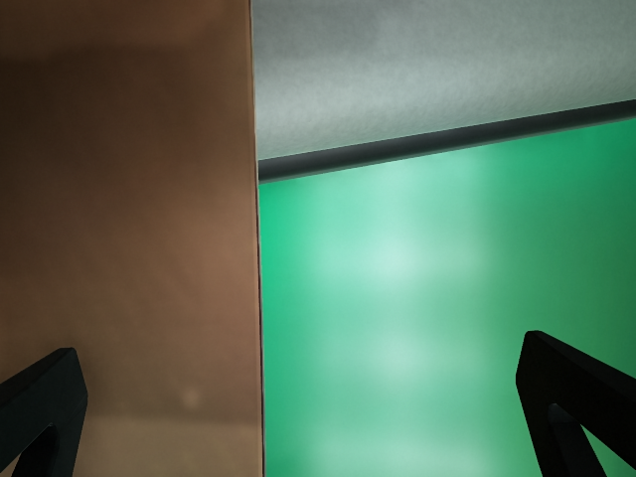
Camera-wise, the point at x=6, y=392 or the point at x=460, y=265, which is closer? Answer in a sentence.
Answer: Of the point at x=6, y=392 and the point at x=460, y=265, the lower depth value goes to the point at x=6, y=392.
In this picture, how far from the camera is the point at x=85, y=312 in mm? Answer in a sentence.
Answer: Looking through the camera, the point at x=85, y=312 is about 132 mm away.
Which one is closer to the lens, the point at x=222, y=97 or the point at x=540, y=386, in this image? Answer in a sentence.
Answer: Looking at the point at x=222, y=97 and the point at x=540, y=386, what sits nearer the lens is the point at x=540, y=386.
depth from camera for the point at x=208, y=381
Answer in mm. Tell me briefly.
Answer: The depth of the point at x=208, y=381 is 130 mm.
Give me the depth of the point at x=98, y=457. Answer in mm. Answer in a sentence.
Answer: The point at x=98, y=457 appears at a camera distance of 131 mm.
